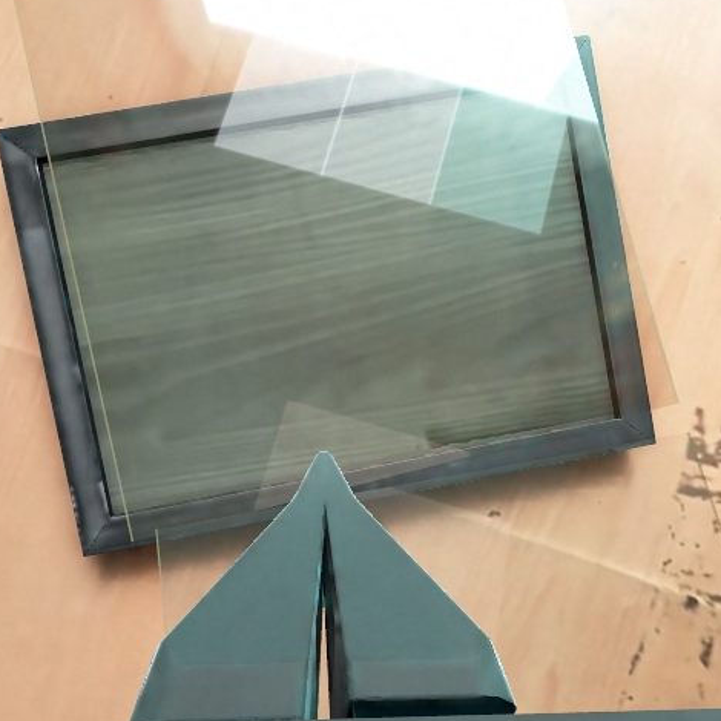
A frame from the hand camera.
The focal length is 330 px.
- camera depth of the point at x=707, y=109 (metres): 0.270
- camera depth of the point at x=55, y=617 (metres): 0.176
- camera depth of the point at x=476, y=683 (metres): 0.035
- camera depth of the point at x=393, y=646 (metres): 0.038
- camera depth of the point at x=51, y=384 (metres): 0.177
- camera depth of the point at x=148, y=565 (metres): 0.188
